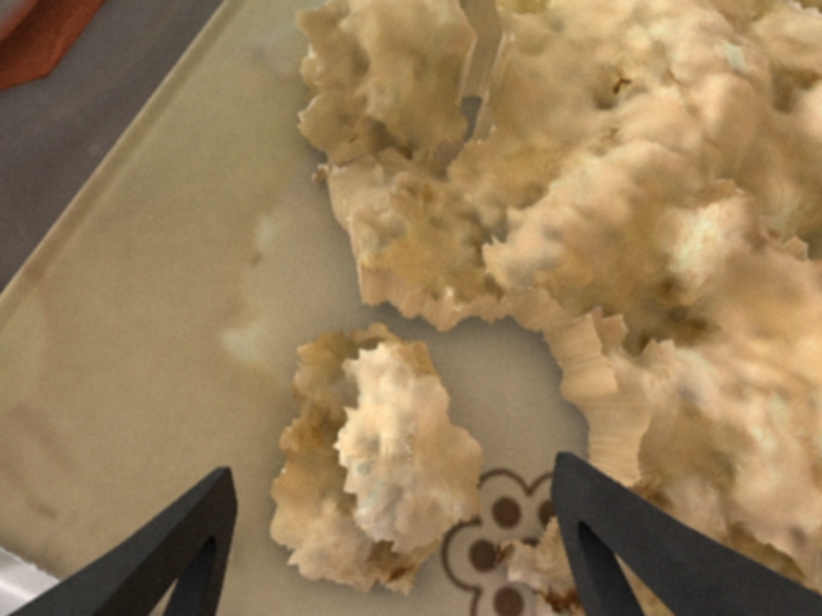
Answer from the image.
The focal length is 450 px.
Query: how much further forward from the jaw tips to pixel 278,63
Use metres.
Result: Roughly 0.146 m.
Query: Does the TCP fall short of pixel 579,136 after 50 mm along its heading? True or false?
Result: True.
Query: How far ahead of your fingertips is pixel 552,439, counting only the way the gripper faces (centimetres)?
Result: 4.3 cm in the pointing direction.
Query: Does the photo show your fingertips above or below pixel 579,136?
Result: The fingertips appear below pixel 579,136 in the photo.
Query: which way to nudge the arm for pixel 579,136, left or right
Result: I'd say right.
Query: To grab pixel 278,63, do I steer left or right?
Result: I'm going with left.
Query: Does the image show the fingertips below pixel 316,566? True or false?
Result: False.
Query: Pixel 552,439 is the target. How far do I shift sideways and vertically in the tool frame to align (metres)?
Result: The gripper should go 0.058 m right and 0.025 m down.
